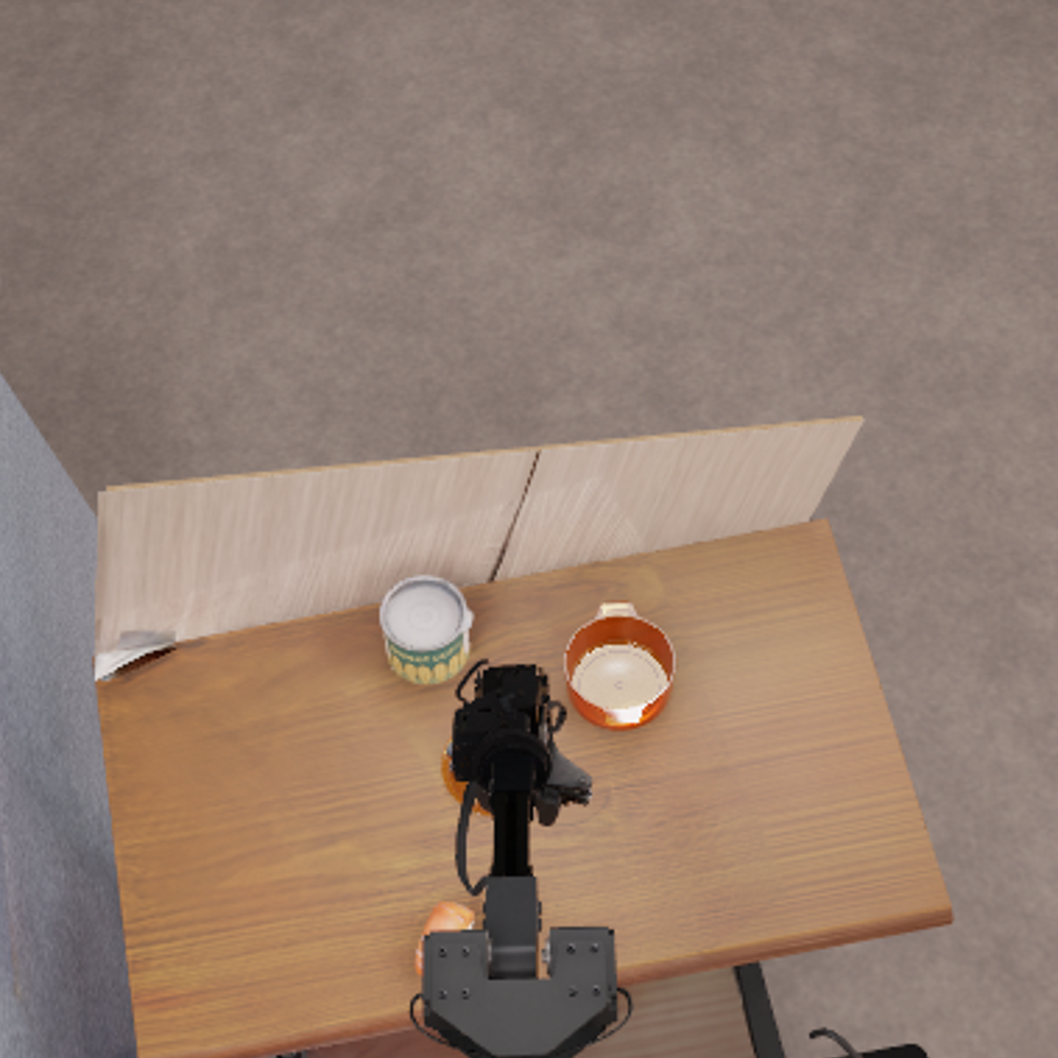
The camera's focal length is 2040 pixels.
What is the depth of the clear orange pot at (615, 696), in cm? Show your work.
Actual size ≈ 9.1 cm
Edges: (575, 631), (663, 711)
Size in the image = √((663 - 575)² + (711 - 631)²) = 119 px
Distance = focal length × actual size / size in the image = 2040 × 9.1 / 119 = 156.0 cm
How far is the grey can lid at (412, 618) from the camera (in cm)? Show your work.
Actual size ≈ 6.7 cm
Edges: (385, 634), (460, 592)
Size in the image = √((460 - 385)² + (634 - 592)²) = 86 px
Distance = focal length × actual size / size in the image = 2040 × 6.7 / 86 = 158.9 cm
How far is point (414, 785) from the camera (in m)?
1.548
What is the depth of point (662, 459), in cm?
151.5
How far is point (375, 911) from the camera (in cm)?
150.3
